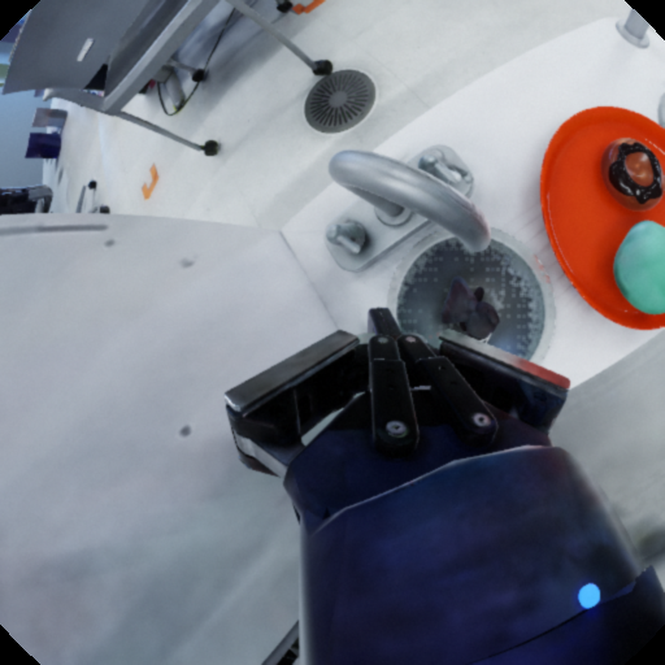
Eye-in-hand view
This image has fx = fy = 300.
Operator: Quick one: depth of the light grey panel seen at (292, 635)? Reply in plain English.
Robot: About 4.4 in from the camera.
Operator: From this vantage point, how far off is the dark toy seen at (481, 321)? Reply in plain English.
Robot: Estimated at 10.4 in.
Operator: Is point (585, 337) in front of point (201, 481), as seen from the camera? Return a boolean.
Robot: False
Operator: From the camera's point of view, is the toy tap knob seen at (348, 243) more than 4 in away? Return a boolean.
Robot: True
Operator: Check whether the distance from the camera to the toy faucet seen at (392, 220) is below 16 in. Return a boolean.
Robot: True
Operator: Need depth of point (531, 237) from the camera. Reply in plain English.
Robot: Its depth is about 8.6 in.
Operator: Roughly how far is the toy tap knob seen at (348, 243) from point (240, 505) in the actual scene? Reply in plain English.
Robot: Straight line: 8.1 in.
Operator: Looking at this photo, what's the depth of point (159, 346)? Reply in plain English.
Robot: Estimated at 6.1 in.
